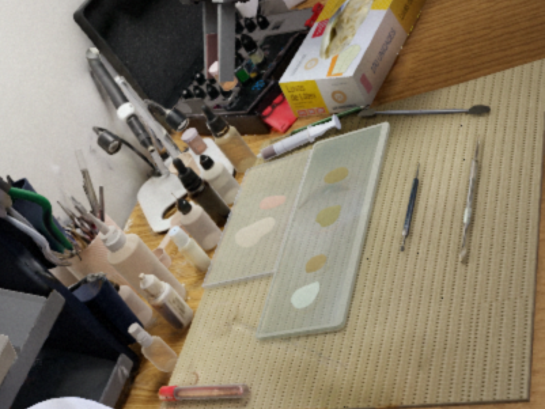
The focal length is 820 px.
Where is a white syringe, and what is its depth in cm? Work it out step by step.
Location: (305, 135)
Edge pixels: (262, 157), (338, 120)
Size in the image = sqrt((338 - 262)^2 + (157 - 120)^2) = 85 px
Physical size ≈ 10.4 cm
Depth = focal length * physical size / size in the image = 820 * 10.4 / 85 = 100.3 cm
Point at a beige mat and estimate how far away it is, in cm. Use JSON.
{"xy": [472, 348], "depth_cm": 65.2}
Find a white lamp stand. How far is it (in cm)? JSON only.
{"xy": [131, 110], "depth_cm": 105.2}
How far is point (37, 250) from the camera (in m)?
0.81
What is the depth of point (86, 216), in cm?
100.2
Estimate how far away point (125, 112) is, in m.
1.05
